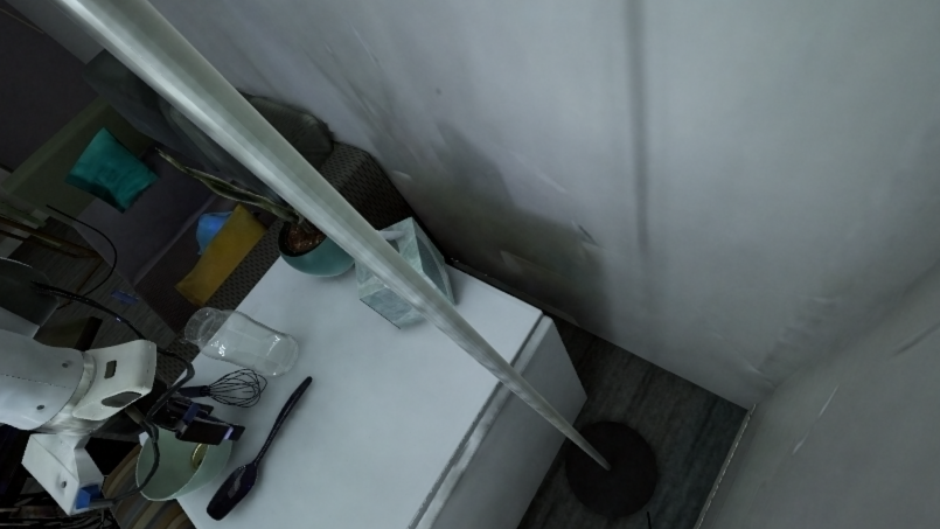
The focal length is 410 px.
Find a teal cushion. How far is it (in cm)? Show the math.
Pixel: (122, 173)
Endpoints: (91, 194), (131, 151)
Apparent size = √((131 - 91)² + (194 - 151)²) = 59 px
Physical size ≈ 22.6 cm
Depth = focal length × physical size / apparent size = 410 × 22.6 / 59 = 157.1 cm
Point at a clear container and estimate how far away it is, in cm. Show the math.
Pixel: (258, 343)
Endpoints: (233, 364), (250, 317)
Apparent size = √((250 - 233)² + (364 - 317)²) = 50 px
Physical size ≈ 8.3 cm
Depth = focal length × physical size / apparent size = 410 × 8.3 / 50 = 68.1 cm
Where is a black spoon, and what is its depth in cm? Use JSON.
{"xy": [232, 489], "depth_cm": 67.9}
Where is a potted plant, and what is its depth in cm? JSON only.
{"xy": [318, 246], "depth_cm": 73.5}
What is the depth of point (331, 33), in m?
0.697
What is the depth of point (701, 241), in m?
0.604
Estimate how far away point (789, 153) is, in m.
0.406
